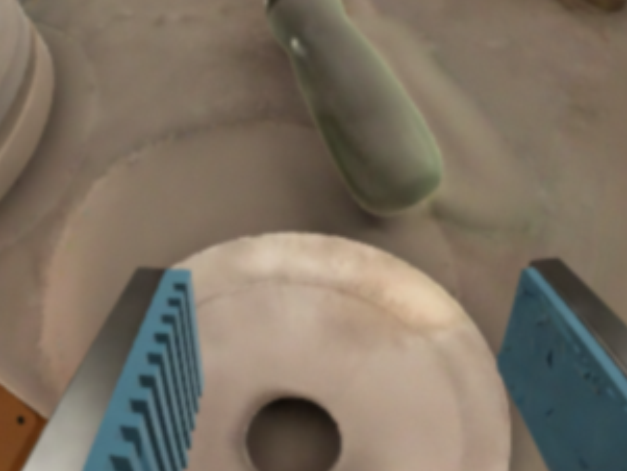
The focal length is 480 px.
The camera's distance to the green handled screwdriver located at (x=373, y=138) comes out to 4.4 inches.
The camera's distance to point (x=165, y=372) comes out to 2.2 inches.
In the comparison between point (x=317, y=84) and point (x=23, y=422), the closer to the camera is point (x=317, y=84).
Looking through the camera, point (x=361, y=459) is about 4.1 inches away.
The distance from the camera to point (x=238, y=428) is 4.2 inches.
